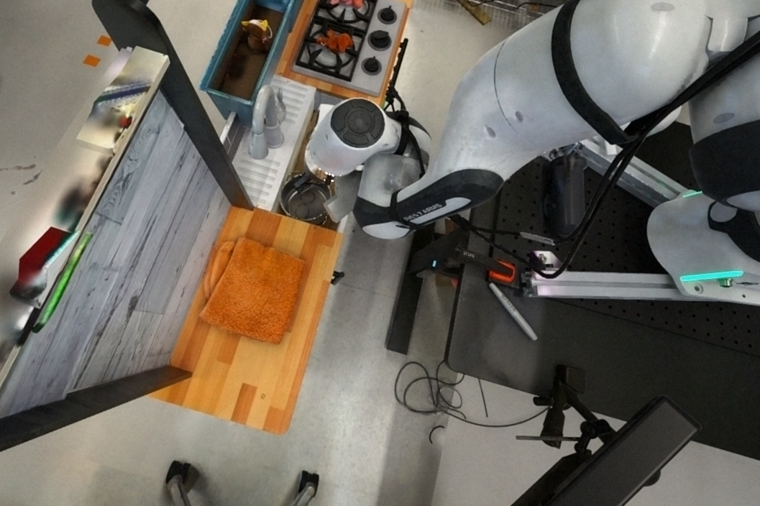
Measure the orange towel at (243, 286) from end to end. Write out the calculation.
True span ≈ 19.2 cm
Edges: (204, 273), (295, 304)
Apparent span = √((295 − 204)² + (304 − 273)²) = 96 px
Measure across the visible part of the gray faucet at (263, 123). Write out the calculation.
True span ≈ 12.9 cm
Edges: (258, 159), (270, 85)
Apparent span = √((270 − 258)² + (159 − 85)²) = 75 px
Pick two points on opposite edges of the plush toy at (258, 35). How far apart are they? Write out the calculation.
True span ≈ 6.5 cm
Edges: (253, 20), (265, 53)
Apparent span = √((265 − 253)² + (53 − 20)²) = 35 px
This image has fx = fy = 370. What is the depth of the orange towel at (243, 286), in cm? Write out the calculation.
Depth = focal length × true span ÷ apparent span = 370 × 19.2 ÷ 96 = 74.0 cm
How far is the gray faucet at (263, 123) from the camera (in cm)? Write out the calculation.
Depth = focal length × true span ÷ apparent span = 370 × 12.9 ÷ 75 = 63.6 cm
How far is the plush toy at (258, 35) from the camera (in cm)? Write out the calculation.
Depth = focal length × true span ÷ apparent span = 370 × 6.5 ÷ 35 = 68.7 cm
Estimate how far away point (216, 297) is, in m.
0.687
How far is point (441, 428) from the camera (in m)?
1.231
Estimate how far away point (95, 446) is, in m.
1.129
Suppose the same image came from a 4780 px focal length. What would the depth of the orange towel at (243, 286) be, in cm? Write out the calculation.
Depth = focal length × true span ÷ apparent span = 4780 × 19.2 ÷ 96 = 956.0 cm
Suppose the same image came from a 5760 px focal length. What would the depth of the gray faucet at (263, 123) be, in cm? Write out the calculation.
Depth = focal length × true span ÷ apparent span = 5760 × 12.9 ÷ 75 = 990.7 cm
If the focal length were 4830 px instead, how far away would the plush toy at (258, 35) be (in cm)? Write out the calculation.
Depth = focal length × true span ÷ apparent span = 4830 × 6.5 ÷ 35 = 897.0 cm
